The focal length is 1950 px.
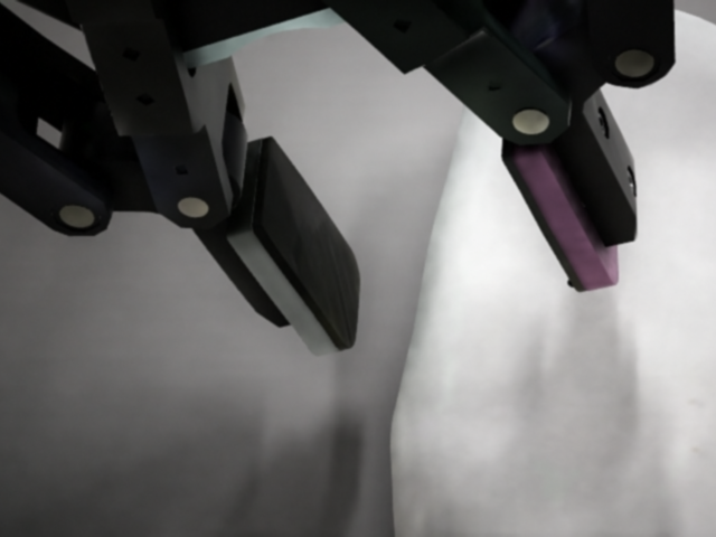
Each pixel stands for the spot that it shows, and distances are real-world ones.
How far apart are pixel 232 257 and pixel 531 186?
2.17 inches

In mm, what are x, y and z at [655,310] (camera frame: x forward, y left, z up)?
(338, -52, -7)

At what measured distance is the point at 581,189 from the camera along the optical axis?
0.309 meters

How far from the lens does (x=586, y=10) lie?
28.3cm

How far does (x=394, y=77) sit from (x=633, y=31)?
0.146m

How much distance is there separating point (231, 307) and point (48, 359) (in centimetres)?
3.6

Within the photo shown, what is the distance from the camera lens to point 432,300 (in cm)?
34.6

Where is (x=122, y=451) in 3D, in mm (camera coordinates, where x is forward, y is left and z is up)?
(358, 43, -34)

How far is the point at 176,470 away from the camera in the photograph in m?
0.354

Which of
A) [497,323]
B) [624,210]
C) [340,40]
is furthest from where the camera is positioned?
[340,40]

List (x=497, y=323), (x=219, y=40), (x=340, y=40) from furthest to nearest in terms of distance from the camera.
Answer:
(x=340, y=40) > (x=497, y=323) > (x=219, y=40)

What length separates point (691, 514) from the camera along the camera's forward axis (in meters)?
0.307

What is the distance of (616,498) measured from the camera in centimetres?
31.0

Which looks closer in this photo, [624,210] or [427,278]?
[624,210]

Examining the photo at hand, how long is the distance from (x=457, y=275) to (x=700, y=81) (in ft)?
0.203

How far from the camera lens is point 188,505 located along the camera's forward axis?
34.9cm

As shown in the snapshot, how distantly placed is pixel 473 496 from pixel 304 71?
0.454 feet

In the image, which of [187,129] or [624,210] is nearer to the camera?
[187,129]

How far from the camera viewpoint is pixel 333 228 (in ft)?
1.128

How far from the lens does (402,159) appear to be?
0.402m

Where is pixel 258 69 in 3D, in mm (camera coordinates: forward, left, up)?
(423, 22, 43)

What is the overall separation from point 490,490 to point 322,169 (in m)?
0.109

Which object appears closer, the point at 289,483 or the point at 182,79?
the point at 182,79
